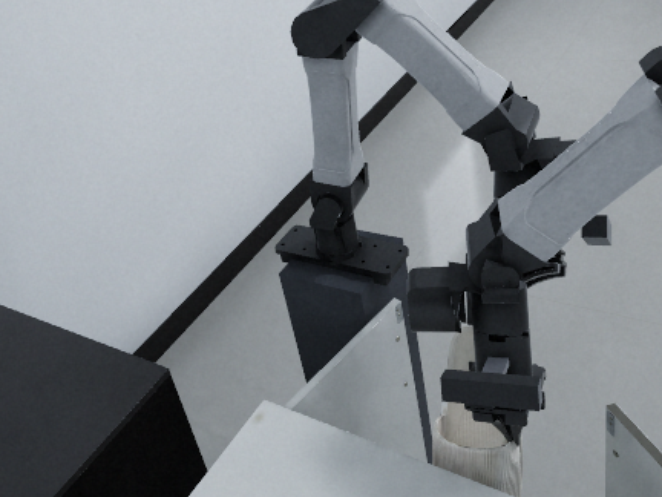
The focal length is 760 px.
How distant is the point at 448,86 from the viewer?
929mm

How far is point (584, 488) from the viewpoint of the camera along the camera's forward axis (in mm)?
1912

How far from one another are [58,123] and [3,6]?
0.341 meters

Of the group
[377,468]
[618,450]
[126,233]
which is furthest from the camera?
[126,233]

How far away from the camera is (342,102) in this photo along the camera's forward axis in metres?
0.998

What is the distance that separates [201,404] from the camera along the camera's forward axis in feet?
7.385

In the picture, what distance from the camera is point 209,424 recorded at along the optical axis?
7.172 ft

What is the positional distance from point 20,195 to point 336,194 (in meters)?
1.099

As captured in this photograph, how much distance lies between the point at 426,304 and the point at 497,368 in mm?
94

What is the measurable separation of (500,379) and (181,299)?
1810mm

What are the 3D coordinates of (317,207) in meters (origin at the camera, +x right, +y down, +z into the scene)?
(-0.023, -0.060, 1.103)

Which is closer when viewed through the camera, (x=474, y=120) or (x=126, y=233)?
(x=474, y=120)

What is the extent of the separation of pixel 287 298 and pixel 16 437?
0.460 m

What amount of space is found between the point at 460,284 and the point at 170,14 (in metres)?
1.657

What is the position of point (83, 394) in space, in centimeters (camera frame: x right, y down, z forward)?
(-36.3, 21.6, 107.7)

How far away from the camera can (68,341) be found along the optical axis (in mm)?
1181

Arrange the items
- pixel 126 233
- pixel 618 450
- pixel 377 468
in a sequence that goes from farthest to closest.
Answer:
pixel 126 233 → pixel 618 450 → pixel 377 468

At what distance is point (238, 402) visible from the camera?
7.346 feet

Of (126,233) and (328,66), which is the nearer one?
(328,66)

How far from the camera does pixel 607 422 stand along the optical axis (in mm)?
987

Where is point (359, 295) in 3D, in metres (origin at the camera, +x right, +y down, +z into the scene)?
(0.034, 0.065, 1.128)

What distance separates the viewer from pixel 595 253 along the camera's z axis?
100.71 inches
